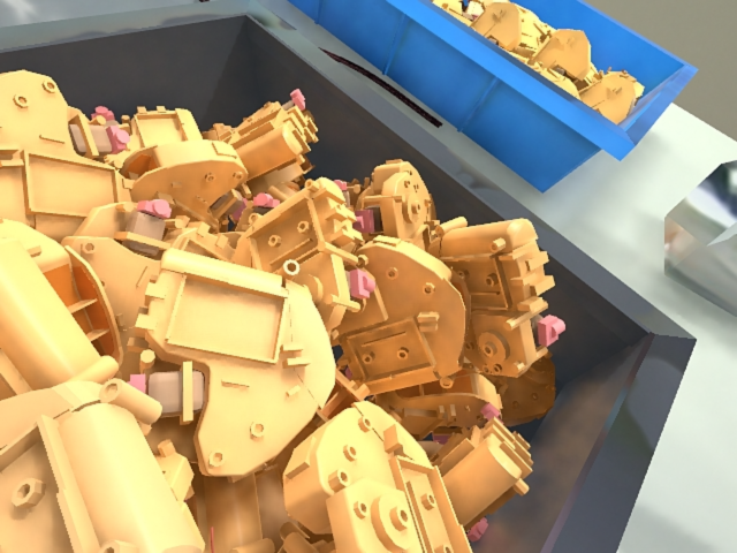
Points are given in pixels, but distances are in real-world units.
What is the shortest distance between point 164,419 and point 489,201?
0.209 m

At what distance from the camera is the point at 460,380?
10.63 inches

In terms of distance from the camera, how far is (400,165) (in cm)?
25.7

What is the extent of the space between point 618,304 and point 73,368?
254mm

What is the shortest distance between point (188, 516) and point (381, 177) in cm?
18.7

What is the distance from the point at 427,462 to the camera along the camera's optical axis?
0.199m

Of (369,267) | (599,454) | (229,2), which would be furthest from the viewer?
(229,2)

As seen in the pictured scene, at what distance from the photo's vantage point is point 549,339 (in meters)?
0.222

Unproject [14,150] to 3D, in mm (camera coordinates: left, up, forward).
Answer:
(147, 52, 192)

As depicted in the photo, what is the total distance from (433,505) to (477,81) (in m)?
0.487

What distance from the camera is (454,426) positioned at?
0.969ft

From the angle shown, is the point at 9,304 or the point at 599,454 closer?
the point at 9,304

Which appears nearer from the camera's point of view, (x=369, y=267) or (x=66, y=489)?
(x=66, y=489)

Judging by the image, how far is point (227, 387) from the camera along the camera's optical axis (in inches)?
6.58

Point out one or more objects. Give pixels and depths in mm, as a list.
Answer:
- gearbox (241,398): 168 mm

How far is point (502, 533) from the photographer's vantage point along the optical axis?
0.220 meters

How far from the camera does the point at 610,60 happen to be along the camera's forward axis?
735 mm

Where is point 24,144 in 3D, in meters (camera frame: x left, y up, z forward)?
(0.149, 0.057, 0.201)
